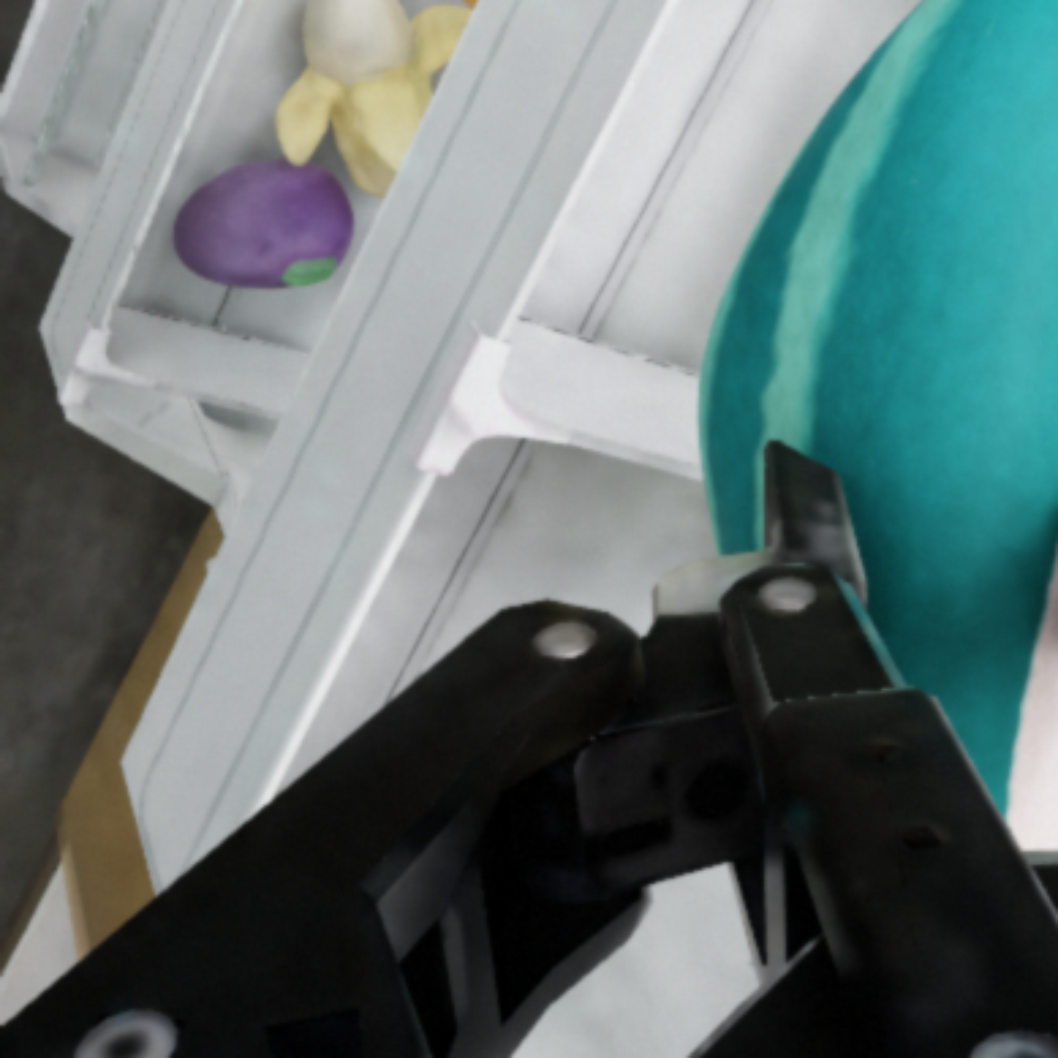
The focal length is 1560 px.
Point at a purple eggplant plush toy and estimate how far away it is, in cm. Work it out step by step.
Pixel: (276, 243)
Endpoints: (174, 223), (352, 223)
Size in the image = 352 − 174 = 178 px
Physical size ≈ 8.3 cm
Distance from the camera = focal length × physical size / size in the image = 1560 × 8.3 / 178 = 72.7 cm
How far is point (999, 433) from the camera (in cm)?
15.0
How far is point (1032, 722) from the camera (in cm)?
16.6
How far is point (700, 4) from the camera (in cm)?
46.6
